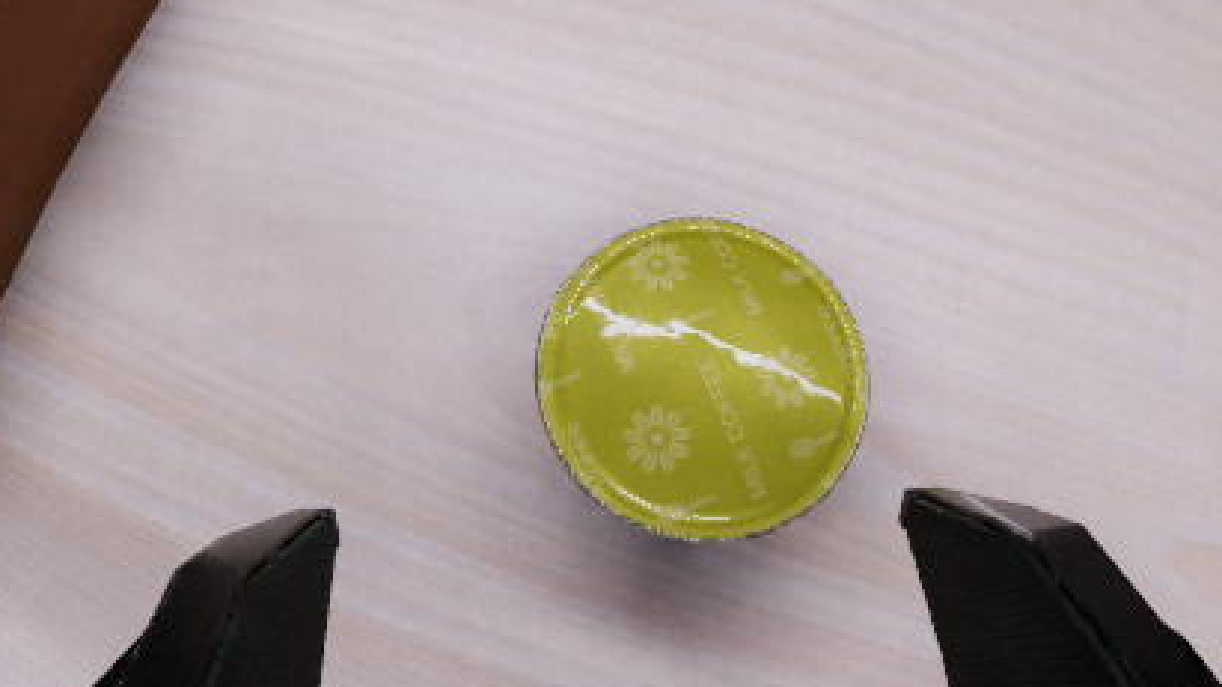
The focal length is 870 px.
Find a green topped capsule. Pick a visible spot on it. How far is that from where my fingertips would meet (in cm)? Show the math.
Where the fingertips would meet: at (631, 527), depth ≈ 10.7 cm
Green topped capsule: at (661, 343), depth ≈ 13.3 cm
Ahead = object depth - fingertip depth = 13.3 - 10.7 = 2.6 cm
Right of the fingertips ≈ 0.6 cm
Down from the fingertips ≈ -2.3 cm
Total distance = √(ahead² + right² + down²) = √(2.6² + 0.6² + (-2.3)²) = 3.5 cm
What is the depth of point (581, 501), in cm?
16.2
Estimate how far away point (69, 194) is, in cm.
18.5
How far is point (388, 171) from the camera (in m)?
0.186
